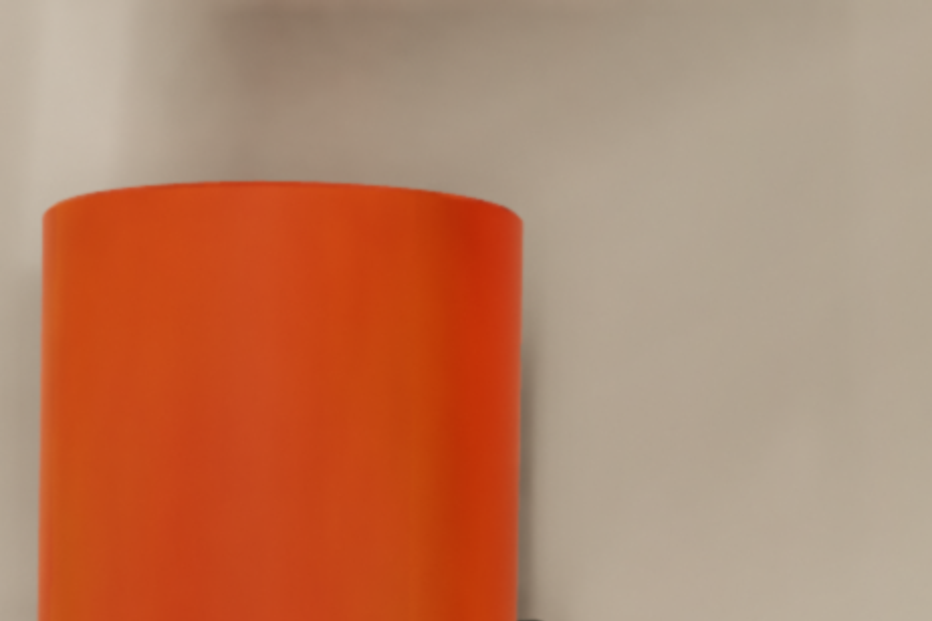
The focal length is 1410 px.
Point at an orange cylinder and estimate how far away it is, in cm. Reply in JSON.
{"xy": [196, 492], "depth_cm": 11.3}
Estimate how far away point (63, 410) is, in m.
0.122
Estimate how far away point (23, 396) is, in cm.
16.8
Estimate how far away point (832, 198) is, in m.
0.164
